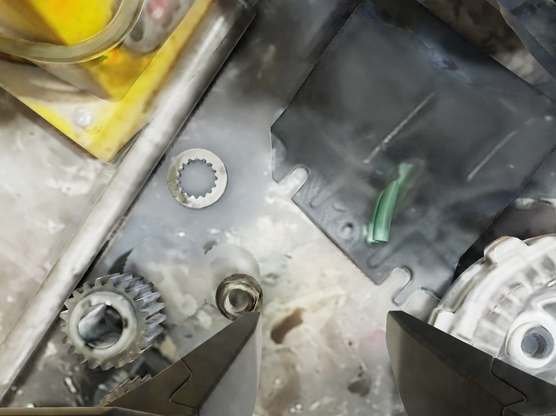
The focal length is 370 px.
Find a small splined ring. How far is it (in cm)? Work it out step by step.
Location: (219, 167)
Edge pixels: (175, 157), (218, 200)
Apparent span = √((218 − 175)² + (200 − 157)²) = 61 px
Real span ≈ 2.8 cm
Distance = focal length × real span / apparent span = 370 × 2.8 / 61 = 17.0 cm
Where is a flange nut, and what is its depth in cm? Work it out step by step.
Location: (221, 301)
Edge pixels: (216, 304), (261, 286)
Apparent span = √((261 − 216)² + (304 − 286)²) = 48 px
Real span ≈ 2.1 cm
Distance = focal length × real span / apparent span = 370 × 2.1 / 48 = 16.2 cm
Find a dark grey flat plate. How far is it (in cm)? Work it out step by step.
Location: (361, 102)
Edge pixels: (333, 243), (479, 48)
Apparent span = √((479 − 333)² + (243 − 48)²) = 244 px
Real span ≈ 11.0 cm
Distance = focal length × real span / apparent span = 370 × 11.0 / 244 = 16.7 cm
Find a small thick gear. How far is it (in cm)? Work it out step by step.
Location: (108, 351)
Edge pixels: (86, 282), (137, 357)
Apparent span = √((137 − 86)² + (357 − 282)²) = 91 px
Real span ≈ 3.8 cm
Distance = focal length × real span / apparent span = 370 × 3.8 / 91 = 15.5 cm
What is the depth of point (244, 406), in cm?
8.3
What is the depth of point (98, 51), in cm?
13.8
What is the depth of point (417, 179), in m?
0.164
